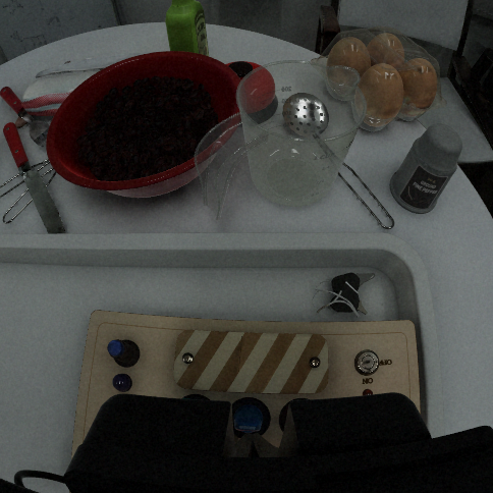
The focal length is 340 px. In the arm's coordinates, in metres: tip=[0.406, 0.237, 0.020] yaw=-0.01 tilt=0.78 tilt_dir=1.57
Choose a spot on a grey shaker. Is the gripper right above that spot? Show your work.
Grey shaker: at (419, 198)
Going straight down, the gripper lands at: (251, 436)
Error right in the picture ≈ 0.130 m
Error up in the picture ≈ 0.159 m
Picture right, in the arm's axes = (cos(yaw), sin(yaw)) = (cos(-0.01), sin(-0.01)) = (1.000, -0.010)
Picture up, in the arm's axes = (-sin(yaw), cos(yaw)) = (0.010, 1.000)
Move = error right · picture right + error up · picture up = 0.130 · (1.000, -0.010) + 0.159 · (0.010, 1.000) = (0.132, 0.158) m
New position = tip + move = (0.406, 0.237) + (0.132, 0.158) = (0.538, 0.395) m
Length of the move = √(0.132² + 0.158²) = 0.206 m
Lined up (within 0.02 m)? 0.206 ≥ 0.02, so no
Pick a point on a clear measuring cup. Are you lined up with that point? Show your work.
Clear measuring cup: at (292, 114)
Going straight down, the gripper lands at: (251, 436)
Error right in the picture ≈ 0.033 m
Error up in the picture ≈ 0.224 m
Picture right, in the arm's axes = (cos(yaw), sin(yaw)) = (cos(-0.01), sin(-0.01)) = (1.000, -0.010)
Picture up, in the arm's axes = (-sin(yaw), cos(yaw)) = (0.010, 1.000)
Move = error right · picture right + error up · picture up = 0.033 · (1.000, -0.010) + 0.224 · (0.010, 1.000) = (0.035, 0.224) m
New position = tip + move = (0.406, 0.237) + (0.035, 0.224) = (0.441, 0.461) m
Length of the move = √(0.035² + 0.224²) = 0.227 m
Lined up (within 0.02 m)? 0.227 ≥ 0.02, so no
